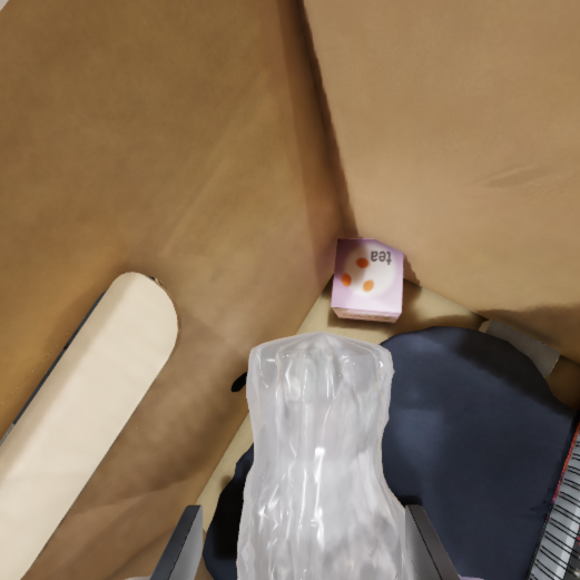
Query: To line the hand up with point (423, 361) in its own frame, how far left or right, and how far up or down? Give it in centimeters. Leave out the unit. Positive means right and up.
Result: [+9.2, +4.5]
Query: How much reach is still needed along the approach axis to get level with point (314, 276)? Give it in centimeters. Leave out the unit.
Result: 11.4
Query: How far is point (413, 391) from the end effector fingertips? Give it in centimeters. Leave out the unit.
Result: 11.6
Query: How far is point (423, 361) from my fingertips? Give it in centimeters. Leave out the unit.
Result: 12.9
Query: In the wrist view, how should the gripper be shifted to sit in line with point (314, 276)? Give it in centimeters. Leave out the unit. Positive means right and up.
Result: [+1.2, +11.0]
